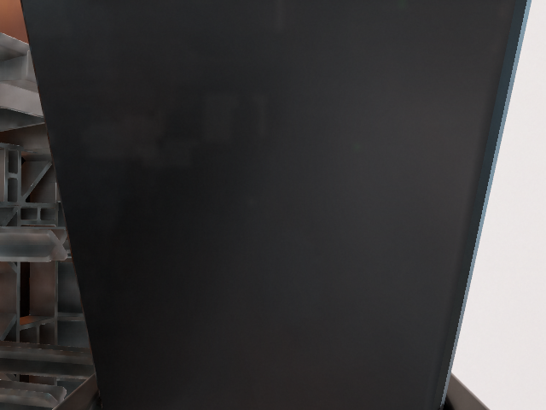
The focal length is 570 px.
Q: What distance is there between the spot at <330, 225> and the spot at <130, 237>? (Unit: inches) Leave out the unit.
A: 0.9
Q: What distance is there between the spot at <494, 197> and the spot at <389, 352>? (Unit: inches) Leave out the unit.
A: 13.3
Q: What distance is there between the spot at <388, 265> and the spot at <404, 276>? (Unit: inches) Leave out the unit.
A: 0.1
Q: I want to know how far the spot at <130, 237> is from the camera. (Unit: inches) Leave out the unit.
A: 2.5
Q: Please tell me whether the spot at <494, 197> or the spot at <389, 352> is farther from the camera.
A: spot at <494, 197>
